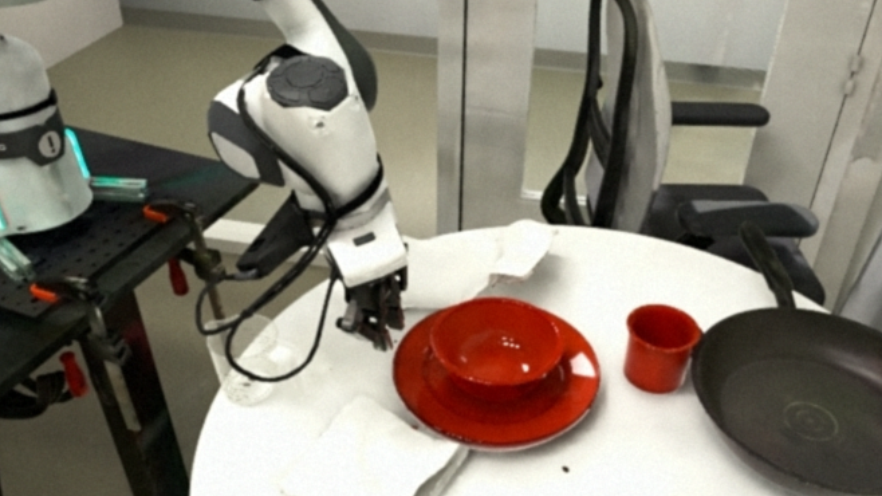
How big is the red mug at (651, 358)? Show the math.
Physical size ≈ 11.5 cm
Edges: (639, 388), (672, 307)
Apparent size = √((672 − 639)² + (388 − 307)²) = 87 px
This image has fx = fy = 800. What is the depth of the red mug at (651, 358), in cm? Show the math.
Depth = focal length × physical size ÷ apparent size = 800 × 11.5 ÷ 87 = 105.7 cm
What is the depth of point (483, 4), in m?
1.937
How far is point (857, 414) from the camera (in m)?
1.000
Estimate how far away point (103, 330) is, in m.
1.016
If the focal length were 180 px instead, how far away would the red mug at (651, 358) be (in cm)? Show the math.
Depth = focal length × physical size ÷ apparent size = 180 × 11.5 ÷ 87 = 23.8 cm
